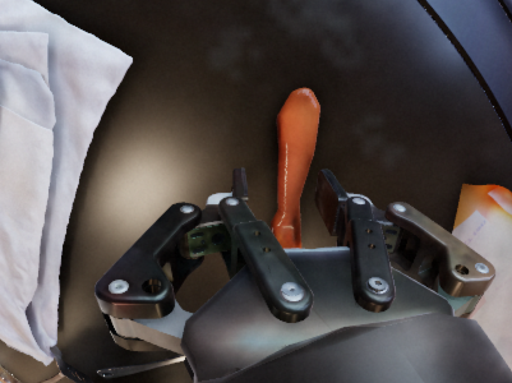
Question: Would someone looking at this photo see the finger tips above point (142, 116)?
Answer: no

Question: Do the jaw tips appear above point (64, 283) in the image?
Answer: yes

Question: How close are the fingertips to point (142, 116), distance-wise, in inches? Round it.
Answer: 4 in

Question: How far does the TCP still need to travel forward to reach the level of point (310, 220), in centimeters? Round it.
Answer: 1 cm

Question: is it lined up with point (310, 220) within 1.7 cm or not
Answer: no

